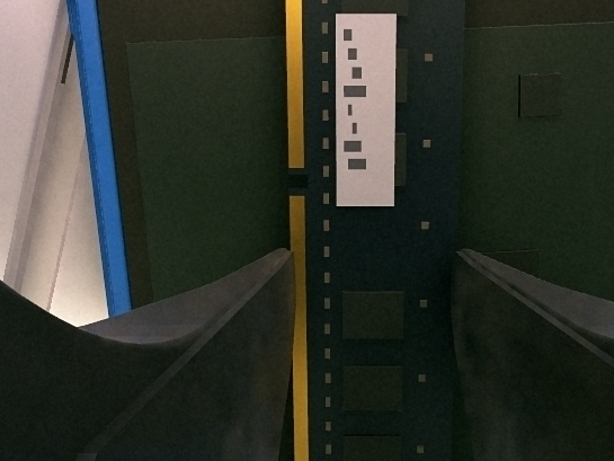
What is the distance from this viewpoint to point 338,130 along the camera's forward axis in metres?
0.123

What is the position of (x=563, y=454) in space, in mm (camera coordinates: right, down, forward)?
(24, 21, 68)

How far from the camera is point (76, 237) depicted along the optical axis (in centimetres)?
17.0

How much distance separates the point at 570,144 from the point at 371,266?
4.6 cm

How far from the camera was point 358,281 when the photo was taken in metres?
0.131

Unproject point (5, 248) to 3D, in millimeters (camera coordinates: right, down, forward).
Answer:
(-69, 4, 171)

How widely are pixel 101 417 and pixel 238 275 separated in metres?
0.053

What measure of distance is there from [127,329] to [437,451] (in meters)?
0.090

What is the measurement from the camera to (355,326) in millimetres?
132

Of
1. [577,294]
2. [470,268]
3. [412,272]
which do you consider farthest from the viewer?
[412,272]

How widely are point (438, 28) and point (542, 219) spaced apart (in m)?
0.045

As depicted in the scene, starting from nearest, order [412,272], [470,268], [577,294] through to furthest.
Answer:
[577,294] < [470,268] < [412,272]

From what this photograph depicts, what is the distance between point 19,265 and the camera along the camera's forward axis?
18.4 centimetres

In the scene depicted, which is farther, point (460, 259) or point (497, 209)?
point (497, 209)

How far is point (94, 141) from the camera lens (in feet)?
0.451

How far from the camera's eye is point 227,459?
0.245 ft

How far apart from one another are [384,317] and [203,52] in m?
0.058

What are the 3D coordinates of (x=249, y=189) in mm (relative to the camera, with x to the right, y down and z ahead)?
(-11, -8, 139)

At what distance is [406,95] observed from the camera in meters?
0.121

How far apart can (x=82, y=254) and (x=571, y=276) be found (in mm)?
108

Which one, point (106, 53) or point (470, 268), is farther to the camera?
point (106, 53)

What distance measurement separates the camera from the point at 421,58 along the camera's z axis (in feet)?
0.396
